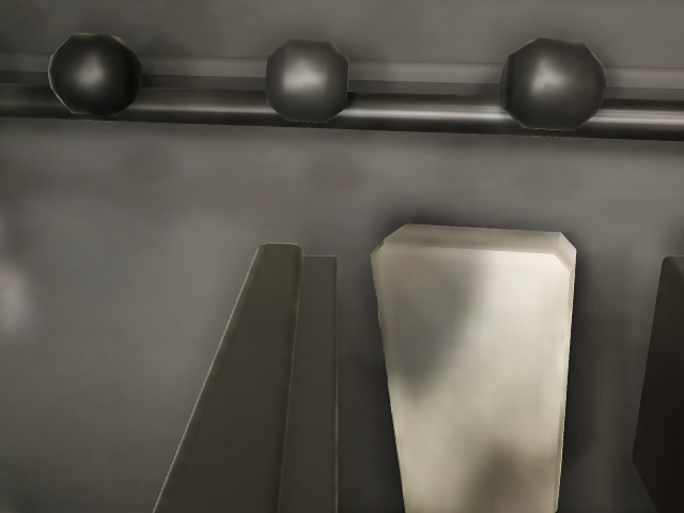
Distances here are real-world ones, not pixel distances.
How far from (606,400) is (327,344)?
5.6 cm

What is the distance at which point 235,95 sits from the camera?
101 mm

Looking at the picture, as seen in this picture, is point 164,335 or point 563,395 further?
point 164,335

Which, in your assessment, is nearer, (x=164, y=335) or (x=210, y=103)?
(x=210, y=103)

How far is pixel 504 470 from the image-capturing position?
0.10 metres

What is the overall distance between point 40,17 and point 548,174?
2.79 inches

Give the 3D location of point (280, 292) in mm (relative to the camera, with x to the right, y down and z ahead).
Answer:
(-5, 3, 70)

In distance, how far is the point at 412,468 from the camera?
0.333 feet

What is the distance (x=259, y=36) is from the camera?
0.369 feet

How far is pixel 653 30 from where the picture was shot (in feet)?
0.33

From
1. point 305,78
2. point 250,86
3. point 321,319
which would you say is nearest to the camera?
point 321,319

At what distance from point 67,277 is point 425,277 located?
5.5 cm

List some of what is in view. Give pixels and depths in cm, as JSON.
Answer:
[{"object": "small off-white tapered block", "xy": [454, 333], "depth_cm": 9.7}]

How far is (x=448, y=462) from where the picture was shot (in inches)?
3.95

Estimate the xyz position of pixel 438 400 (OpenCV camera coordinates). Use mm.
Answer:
(11, 16, 99)

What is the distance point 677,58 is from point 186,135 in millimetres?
61

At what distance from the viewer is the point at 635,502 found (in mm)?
109

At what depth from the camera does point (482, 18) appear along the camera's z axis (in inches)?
4.14
